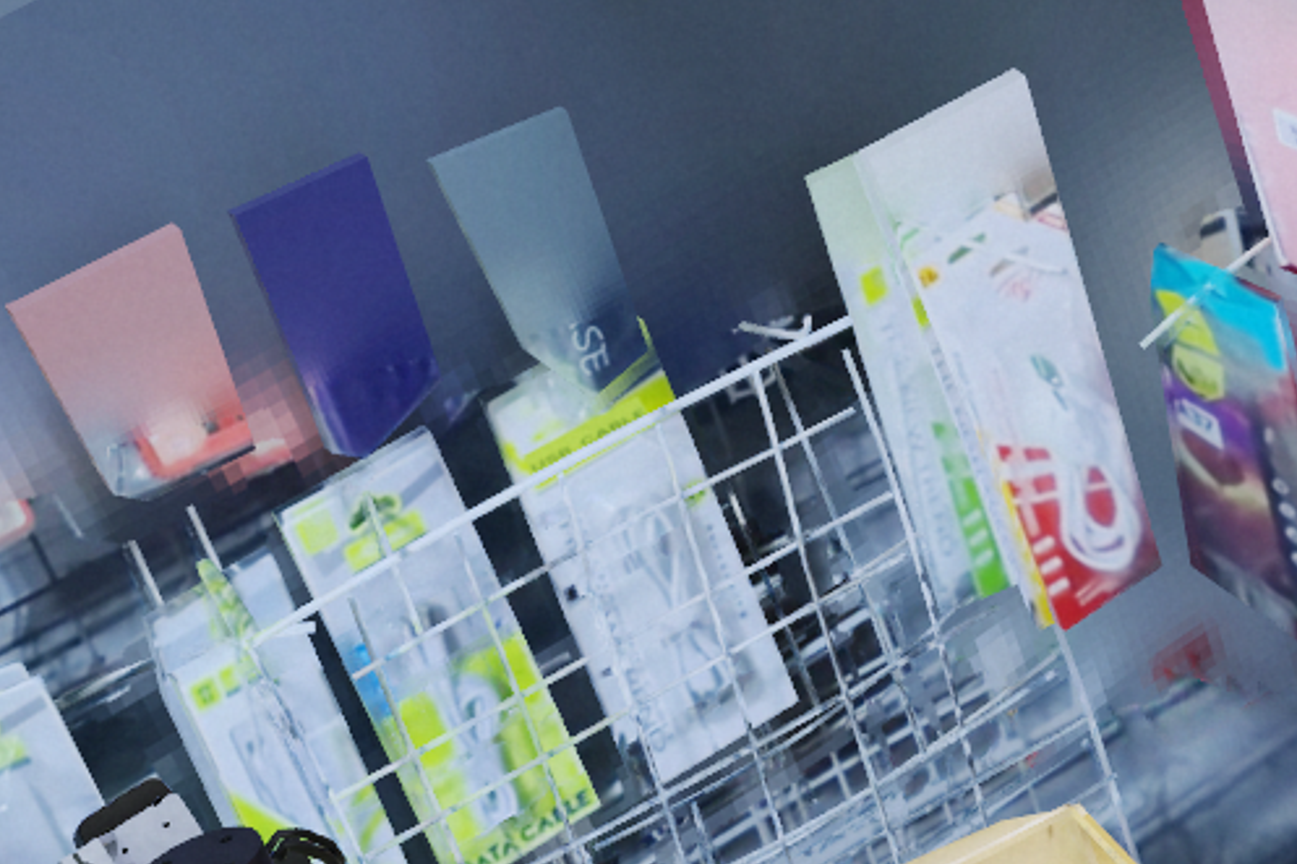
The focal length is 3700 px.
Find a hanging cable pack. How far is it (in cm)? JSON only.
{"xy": [951, 191], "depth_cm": 171.8}
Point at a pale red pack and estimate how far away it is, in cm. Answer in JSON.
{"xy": [144, 340], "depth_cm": 160.4}
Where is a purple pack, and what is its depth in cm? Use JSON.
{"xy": [371, 361], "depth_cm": 163.7}
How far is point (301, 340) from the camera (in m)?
1.617
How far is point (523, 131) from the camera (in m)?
1.649
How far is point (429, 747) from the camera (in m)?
1.706
